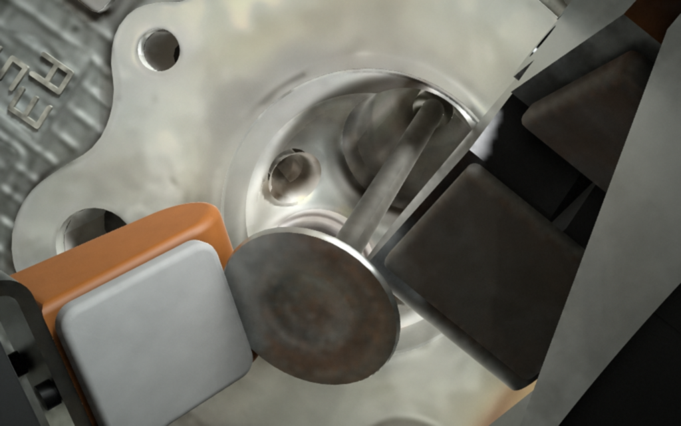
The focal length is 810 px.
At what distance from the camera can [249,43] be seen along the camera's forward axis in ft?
0.48

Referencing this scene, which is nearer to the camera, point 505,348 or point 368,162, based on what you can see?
point 505,348

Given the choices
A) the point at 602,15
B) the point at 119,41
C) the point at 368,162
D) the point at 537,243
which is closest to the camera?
the point at 602,15

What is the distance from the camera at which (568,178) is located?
0.10 metres

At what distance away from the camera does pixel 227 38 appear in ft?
0.48

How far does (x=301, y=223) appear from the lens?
0.16 m

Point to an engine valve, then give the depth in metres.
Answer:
(300, 294), 0.116 metres

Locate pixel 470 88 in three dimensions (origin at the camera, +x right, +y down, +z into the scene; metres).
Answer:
(0.024, -0.022, 0.146)

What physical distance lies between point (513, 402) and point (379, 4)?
3.11 inches

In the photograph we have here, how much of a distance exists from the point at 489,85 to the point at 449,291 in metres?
0.05

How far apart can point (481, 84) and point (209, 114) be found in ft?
0.16

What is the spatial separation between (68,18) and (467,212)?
89 mm

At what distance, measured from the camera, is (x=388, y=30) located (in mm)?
145

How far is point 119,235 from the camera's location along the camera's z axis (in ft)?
0.40

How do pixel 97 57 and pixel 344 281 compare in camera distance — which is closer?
pixel 344 281

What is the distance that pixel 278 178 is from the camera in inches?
6.37

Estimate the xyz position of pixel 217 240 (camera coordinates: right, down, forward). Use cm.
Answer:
(-1.8, 0.4, 11.9)

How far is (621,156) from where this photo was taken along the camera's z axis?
28mm
